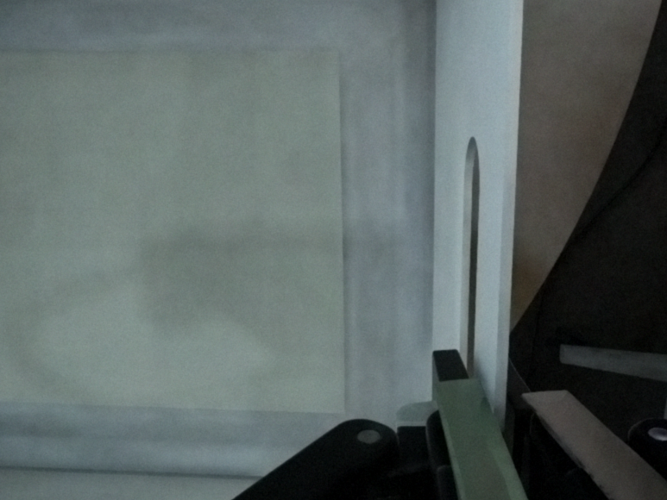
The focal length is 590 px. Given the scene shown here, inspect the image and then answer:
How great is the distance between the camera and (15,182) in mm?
294

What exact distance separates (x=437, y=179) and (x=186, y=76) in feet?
0.41

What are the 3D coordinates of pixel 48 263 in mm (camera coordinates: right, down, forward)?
(-140, 7, 300)

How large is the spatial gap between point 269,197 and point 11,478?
8.23 inches

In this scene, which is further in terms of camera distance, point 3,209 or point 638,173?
point 638,173

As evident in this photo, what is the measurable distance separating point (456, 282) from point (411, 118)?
0.342 ft

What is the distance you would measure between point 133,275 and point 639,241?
100.8 cm

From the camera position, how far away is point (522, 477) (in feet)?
0.42

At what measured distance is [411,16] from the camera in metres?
0.27

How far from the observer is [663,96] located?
100.3 centimetres

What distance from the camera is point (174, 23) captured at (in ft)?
0.91

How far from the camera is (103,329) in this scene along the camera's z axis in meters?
0.30

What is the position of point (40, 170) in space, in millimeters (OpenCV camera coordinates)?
(-139, -38, 291)

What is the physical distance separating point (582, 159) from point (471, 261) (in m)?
0.08

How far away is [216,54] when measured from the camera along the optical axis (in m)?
0.27

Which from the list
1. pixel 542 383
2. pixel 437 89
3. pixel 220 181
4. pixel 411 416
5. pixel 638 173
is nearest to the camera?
pixel 411 416

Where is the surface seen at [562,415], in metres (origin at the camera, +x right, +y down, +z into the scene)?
(0.042, 0.031, 0.106)

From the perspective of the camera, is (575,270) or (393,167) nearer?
(393,167)

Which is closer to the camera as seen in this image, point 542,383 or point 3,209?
point 3,209

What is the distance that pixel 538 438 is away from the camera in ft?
0.38

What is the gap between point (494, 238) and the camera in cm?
13.2

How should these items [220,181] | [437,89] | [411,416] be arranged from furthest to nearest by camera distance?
1. [220,181]
2. [437,89]
3. [411,416]

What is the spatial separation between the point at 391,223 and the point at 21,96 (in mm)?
184
